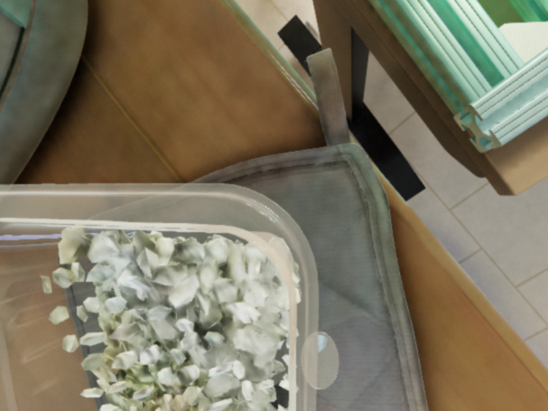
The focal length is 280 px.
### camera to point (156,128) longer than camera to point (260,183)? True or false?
true

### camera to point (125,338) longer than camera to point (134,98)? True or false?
false

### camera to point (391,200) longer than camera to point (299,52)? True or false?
false

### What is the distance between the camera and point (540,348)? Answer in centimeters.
83.6 cm

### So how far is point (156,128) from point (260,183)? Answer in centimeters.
7.5 cm

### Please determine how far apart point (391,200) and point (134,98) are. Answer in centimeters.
15.5 cm

